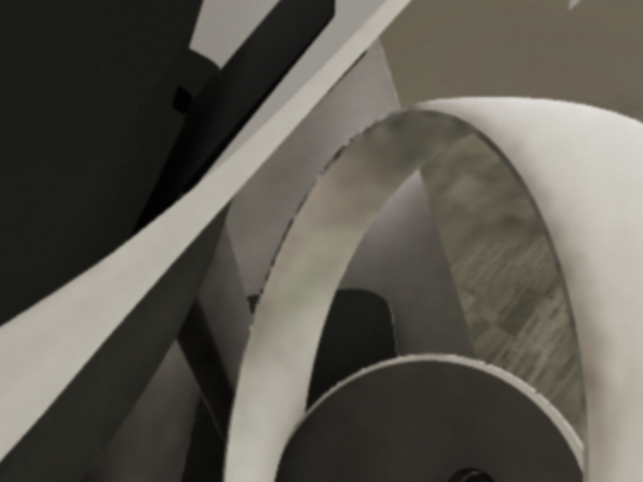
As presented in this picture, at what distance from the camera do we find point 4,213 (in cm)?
4.5

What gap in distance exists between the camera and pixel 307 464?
0.104 metres

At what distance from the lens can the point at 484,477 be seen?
0.290 feet

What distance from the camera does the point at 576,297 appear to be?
0.034 meters

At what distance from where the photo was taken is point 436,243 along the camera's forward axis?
264 millimetres

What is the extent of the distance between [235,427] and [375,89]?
1.174 feet

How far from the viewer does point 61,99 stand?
0.193 ft

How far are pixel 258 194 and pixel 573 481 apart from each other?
25.3 centimetres

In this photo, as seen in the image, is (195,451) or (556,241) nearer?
(556,241)

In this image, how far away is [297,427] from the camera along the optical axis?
11.1cm

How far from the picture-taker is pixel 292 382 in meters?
0.114

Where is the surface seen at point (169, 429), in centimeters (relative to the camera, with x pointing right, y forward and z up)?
(-5.8, 19.5, -7.4)

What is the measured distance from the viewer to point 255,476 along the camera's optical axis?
3.97 inches

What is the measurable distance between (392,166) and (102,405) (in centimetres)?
6.0

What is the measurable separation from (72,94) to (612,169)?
58mm

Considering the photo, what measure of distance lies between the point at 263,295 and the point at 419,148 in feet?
0.147

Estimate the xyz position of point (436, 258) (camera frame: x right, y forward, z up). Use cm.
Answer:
(6.1, 25.5, -1.0)

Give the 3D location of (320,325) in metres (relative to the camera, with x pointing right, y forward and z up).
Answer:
(0.001, 0.118, -0.021)

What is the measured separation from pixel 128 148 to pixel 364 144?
3.4 centimetres
